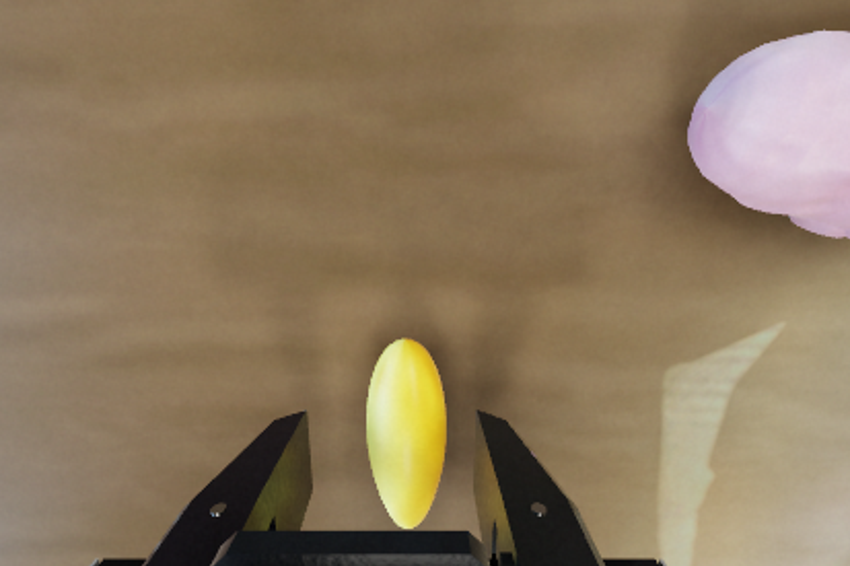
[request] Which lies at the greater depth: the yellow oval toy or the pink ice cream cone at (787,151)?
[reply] yellow oval toy
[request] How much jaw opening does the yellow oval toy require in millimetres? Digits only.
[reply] 21
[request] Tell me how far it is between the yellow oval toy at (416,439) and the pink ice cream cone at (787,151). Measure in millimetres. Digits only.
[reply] 99
